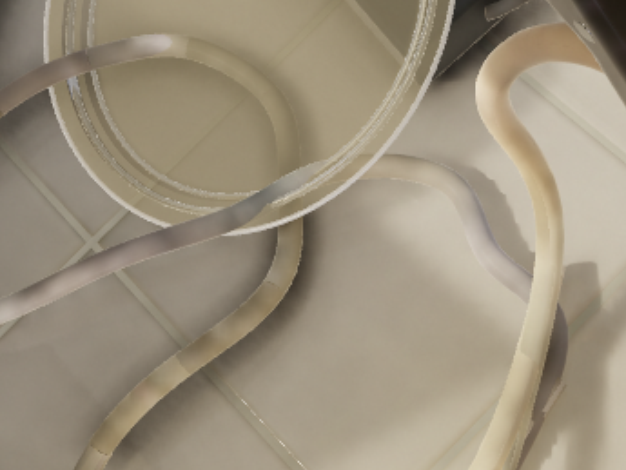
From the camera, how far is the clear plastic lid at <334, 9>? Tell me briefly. Approximately 42.8 centimeters.
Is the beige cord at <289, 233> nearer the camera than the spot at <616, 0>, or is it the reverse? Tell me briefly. The spot at <616, 0>, by the look of it.
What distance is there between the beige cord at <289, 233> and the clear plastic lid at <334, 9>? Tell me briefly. ~8.1 centimeters
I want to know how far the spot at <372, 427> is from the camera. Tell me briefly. I'd estimate 40.6 centimeters.
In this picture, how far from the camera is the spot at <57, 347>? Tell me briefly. 44.9 centimeters, roughly.
